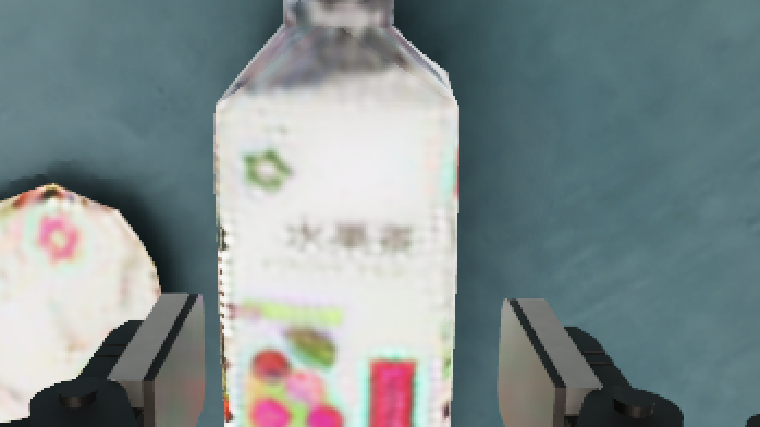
Left or right: which way must the jaws travel to line up with the point at (231, 327)?
Answer:
left
Is the gripper going to be short of the point at (321, 133) even after moving 7.8 centimetres in the direction it points? Answer yes or no.
Answer:
no
What's the along-axis gap between the gripper tips and the point at (338, 334)? (Unit: centimeters)
Answer:
~5.4 centimetres
Distance and direction, both horizontal and vertical, from the gripper's aim to the point at (321, 133)? (Unit: centimeters)
Answer:
left 0.7 centimetres, then up 3.1 centimetres
